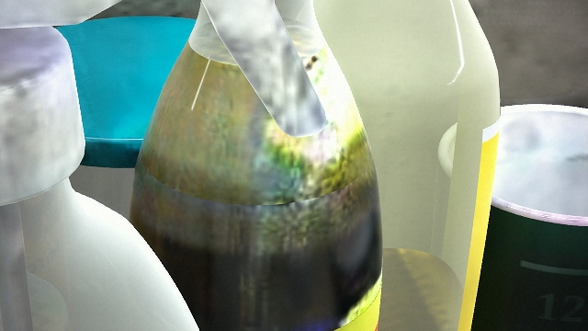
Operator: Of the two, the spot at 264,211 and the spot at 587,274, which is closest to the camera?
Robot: Going with the spot at 264,211.
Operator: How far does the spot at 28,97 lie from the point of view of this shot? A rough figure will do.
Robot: Roughly 16 cm from the viewpoint.
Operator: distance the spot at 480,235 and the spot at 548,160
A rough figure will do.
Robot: Around 13 cm, point to point.
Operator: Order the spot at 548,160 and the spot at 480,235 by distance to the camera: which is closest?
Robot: The spot at 480,235 sits closer.
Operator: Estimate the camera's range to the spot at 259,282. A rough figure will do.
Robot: The spot at 259,282 sits about 29 cm away.
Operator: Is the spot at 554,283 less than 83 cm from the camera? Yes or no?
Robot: yes
